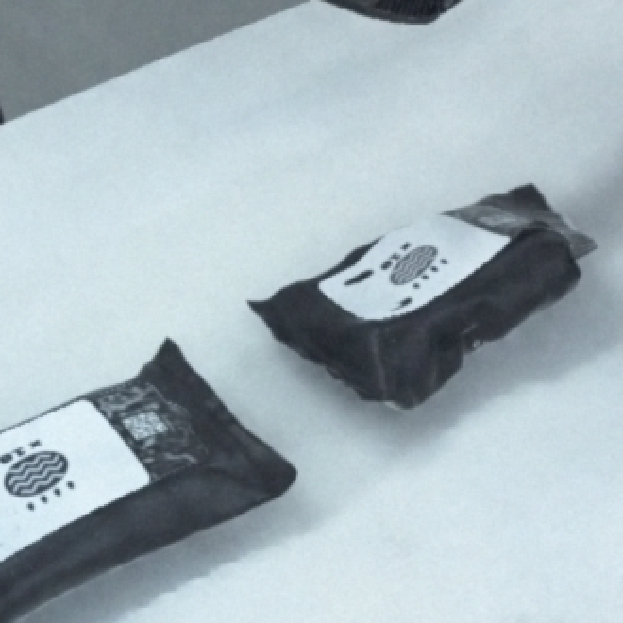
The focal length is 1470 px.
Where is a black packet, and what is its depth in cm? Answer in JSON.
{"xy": [429, 304], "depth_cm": 54.4}
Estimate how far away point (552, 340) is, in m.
0.575
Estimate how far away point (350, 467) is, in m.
0.542
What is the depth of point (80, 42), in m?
2.301
